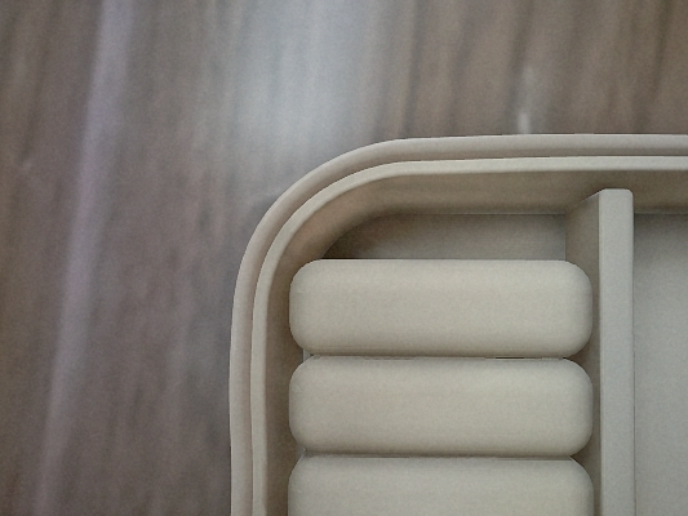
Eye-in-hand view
Checking: how far is pixel <254, 245> from pixel <368, 391>, in m?
0.02 m.
camera to pixel <254, 245> distance pls
[a] 0.11 m [b] 0.19 m
[a]
How far are pixel <462, 320> and pixel <626, 205> from each other?
[a] 0.02 m [b] 0.05 m [c] 0.11 m
[a]
I'm wondering how far pixel <75, 334> is from pixel <627, 179>.
[a] 0.04 m [b] 0.08 m [c] 0.02 m
[b]
What's the depth to pixel <627, 179>?
[a] 0.25 m [b] 0.11 m [c] 0.02 m [d] 0.05 m
[b]
How far does pixel <462, 320> lie from the point of view of this shot?
[a] 0.11 m [b] 0.36 m [c] 0.20 m
[a]
Along the viewing direction, how far away is pixel <336, 489>?
[a] 0.22 m [b] 0.11 m
[b]
